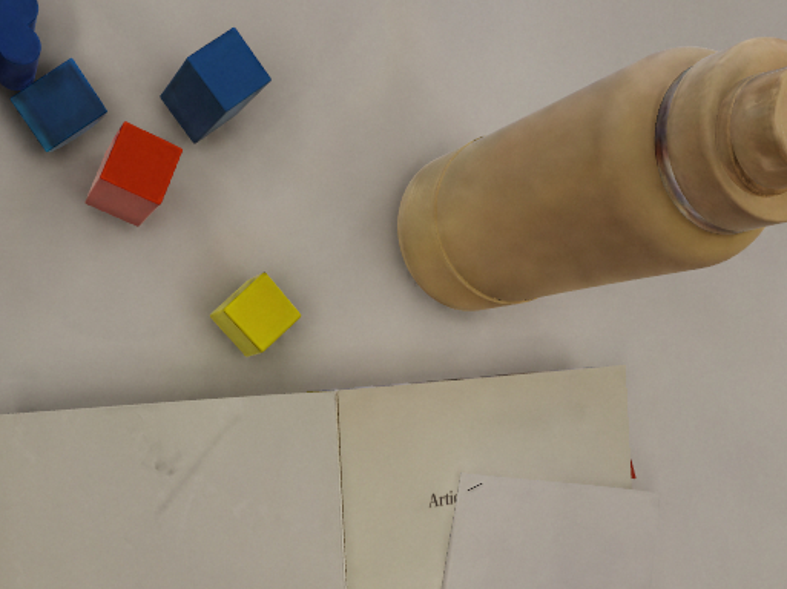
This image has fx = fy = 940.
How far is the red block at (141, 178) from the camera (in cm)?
43.0
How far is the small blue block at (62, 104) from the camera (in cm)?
45.1
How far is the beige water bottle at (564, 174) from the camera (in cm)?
42.0
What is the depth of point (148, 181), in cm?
42.4
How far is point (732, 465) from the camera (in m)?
0.641
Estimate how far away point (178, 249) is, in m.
0.489
